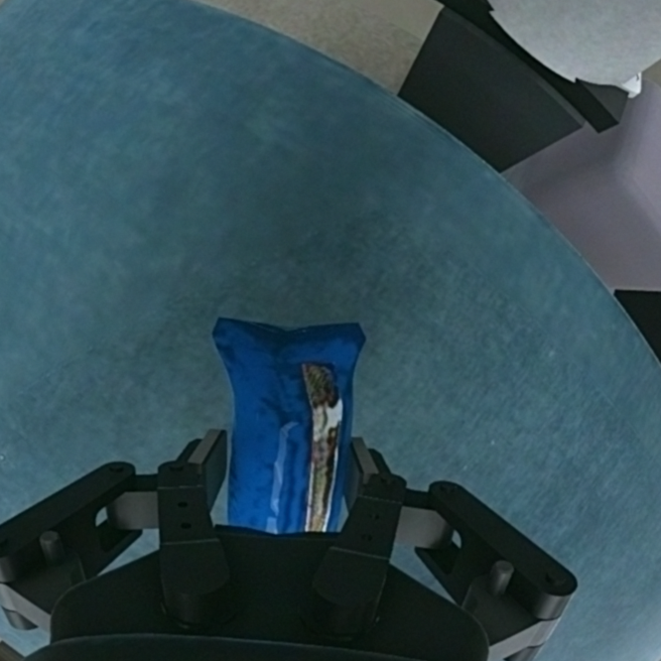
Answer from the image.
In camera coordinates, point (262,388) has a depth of 129 millimetres.
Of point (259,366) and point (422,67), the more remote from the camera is point (422,67).
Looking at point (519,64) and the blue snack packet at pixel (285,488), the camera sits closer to the blue snack packet at pixel (285,488).
